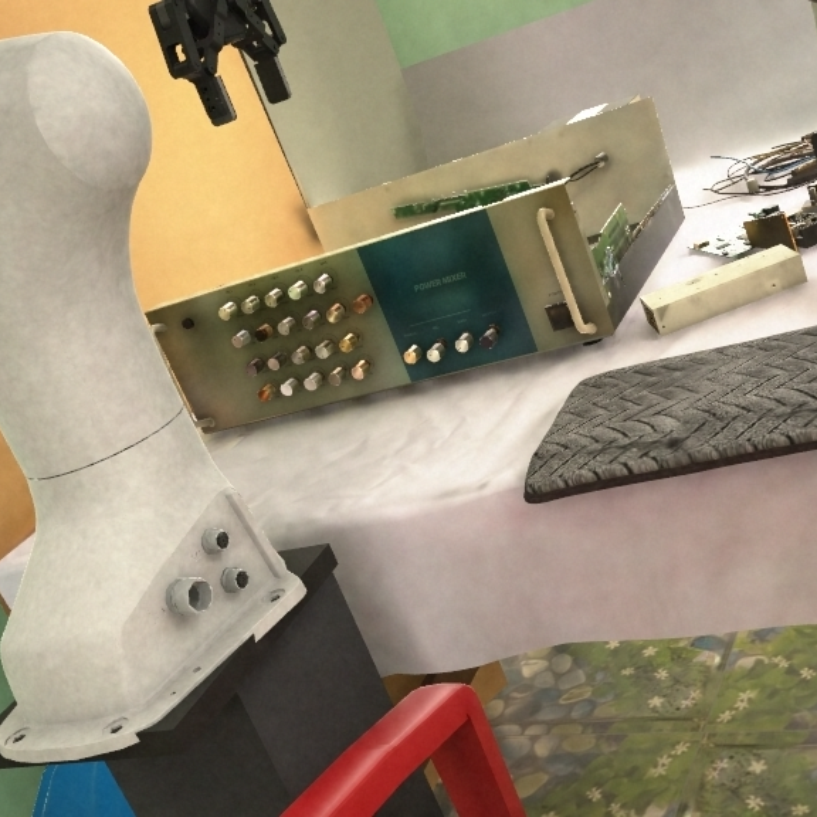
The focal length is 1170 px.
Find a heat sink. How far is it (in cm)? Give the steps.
Location: (690, 307)
Edges: (647, 318), (802, 259)
Size in the image = √((802 - 647)² + (318 - 259)²) = 166 px
Physical size ≈ 14.8 cm
Distance from the camera = focal length × physical size / size in the image = 1170 × 14.8 / 166 = 104.3 cm
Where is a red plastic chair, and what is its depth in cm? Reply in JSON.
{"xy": [474, 758], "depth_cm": 81.7}
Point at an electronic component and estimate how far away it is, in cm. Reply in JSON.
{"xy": [793, 227], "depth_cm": 115.3}
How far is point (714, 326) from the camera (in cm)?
103.1
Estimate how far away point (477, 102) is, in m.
1.944
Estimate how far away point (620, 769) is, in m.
1.624
